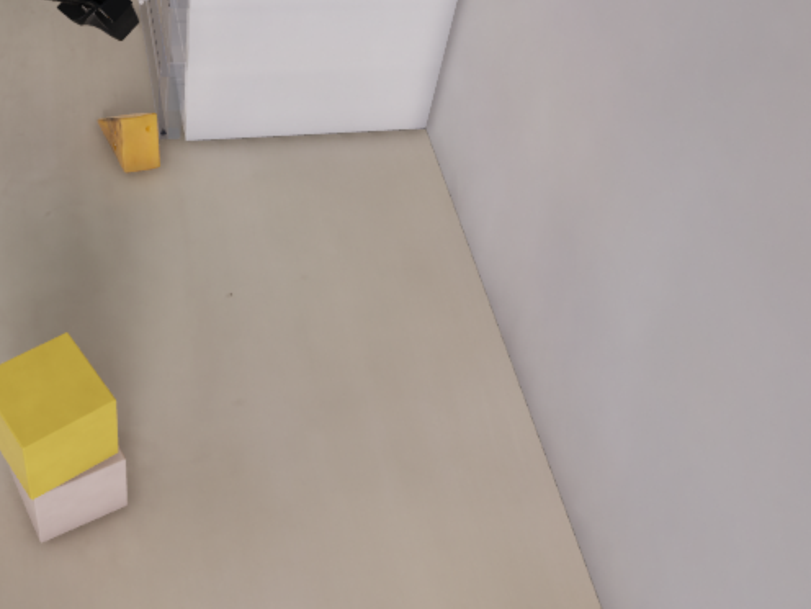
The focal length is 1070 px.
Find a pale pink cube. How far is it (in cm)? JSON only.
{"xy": [58, 509], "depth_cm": 67.1}
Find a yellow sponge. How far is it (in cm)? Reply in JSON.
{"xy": [138, 130], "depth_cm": 91.0}
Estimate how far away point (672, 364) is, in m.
0.60
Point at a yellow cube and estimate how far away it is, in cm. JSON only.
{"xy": [46, 393], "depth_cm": 62.8}
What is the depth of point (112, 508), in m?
0.71
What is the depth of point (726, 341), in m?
0.55
